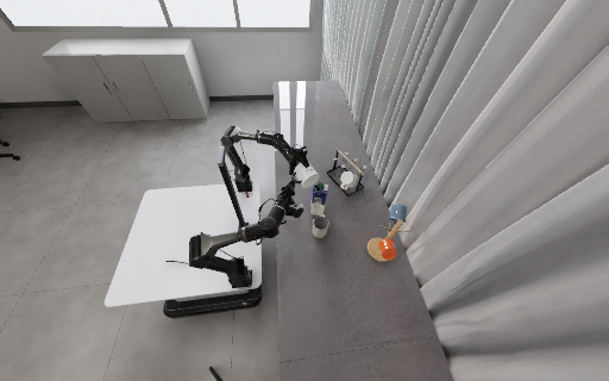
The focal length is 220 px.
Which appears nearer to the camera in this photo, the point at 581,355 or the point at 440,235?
the point at 581,355

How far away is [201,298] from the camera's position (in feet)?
5.198

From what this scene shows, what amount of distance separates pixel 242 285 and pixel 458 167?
102.3cm

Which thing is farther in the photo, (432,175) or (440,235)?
(432,175)

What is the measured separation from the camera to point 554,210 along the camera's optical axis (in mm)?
484

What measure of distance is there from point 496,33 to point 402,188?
26.23 inches

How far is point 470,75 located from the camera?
0.677 metres

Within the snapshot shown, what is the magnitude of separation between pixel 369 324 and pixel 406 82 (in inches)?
42.54

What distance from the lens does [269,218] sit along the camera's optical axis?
0.803m

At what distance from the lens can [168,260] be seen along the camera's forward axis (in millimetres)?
1167

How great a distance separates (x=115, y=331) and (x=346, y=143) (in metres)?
2.148

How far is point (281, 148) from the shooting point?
3.485ft

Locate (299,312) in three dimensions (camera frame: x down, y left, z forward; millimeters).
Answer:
(529, 23, 975)

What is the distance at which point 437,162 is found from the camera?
94.2 centimetres

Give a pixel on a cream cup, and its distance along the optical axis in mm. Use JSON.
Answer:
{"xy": [318, 223], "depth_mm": 1215}

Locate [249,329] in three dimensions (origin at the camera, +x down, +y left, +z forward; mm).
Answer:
(1016, 405, 1647)

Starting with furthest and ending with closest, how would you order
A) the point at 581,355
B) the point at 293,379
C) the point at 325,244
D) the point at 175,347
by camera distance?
the point at 175,347
the point at 325,244
the point at 293,379
the point at 581,355

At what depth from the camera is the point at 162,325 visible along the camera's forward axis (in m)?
1.638
